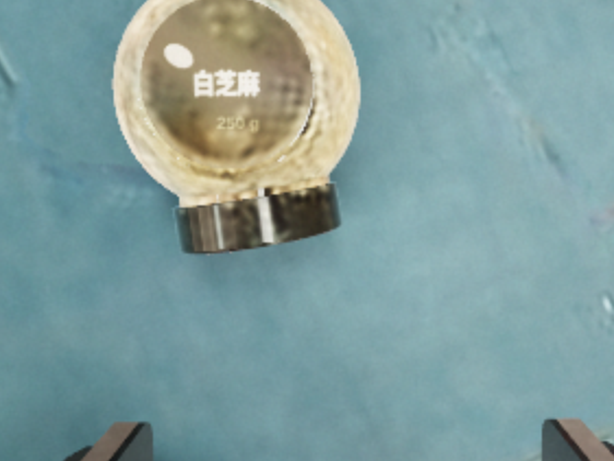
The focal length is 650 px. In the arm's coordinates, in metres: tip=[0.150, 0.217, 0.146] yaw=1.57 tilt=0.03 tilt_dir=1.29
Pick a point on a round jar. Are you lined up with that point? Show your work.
Round jar: pixel (189, 103)
Going straight down, the gripper lands at: (335, 297)
Offset right in the image: about -0.050 m
Offset up in the image: about 0.083 m
Image right, in the arm's axes = (cos(yaw), sin(yaw)) = (cos(1.57), sin(1.57)) = (0.001, 1.000)
Image up, in the arm's axes = (-sin(yaw), cos(yaw)) = (-1.000, 0.001)
Move = offset right * image right + offset up * image up = -0.050 * (0.001, 1.000) + 0.083 * (-1.000, 0.001) = (-0.083, -0.050) m
Goal = tip + move = (0.150, 0.217) + (-0.083, -0.050) = (0.067, 0.167) m
Length of the move = sqrt((-0.083)^2 + (-0.050)^2) = 0.097 m
Lined up (within 0.02 m)? 0.097 >= 0.02, so no
